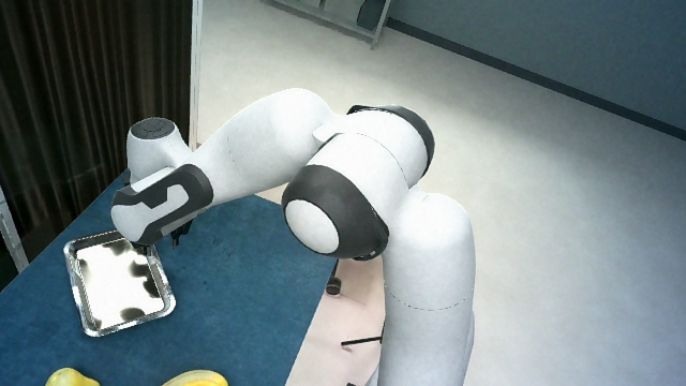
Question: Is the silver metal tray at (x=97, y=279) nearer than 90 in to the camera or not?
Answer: Yes.

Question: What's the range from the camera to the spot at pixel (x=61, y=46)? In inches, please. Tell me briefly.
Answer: The spot at pixel (x=61, y=46) sits about 38.9 in away.

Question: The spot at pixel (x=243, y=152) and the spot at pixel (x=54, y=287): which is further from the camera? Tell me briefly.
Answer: The spot at pixel (x=54, y=287) lies farther out.

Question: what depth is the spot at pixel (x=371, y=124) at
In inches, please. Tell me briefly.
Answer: Estimated at 20.4 in.

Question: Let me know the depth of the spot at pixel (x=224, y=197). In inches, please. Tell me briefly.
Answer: Approximately 24.2 in.

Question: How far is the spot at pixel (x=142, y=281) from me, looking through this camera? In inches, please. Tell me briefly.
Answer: Around 40.5 in.

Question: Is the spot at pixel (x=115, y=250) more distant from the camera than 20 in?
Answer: Yes.

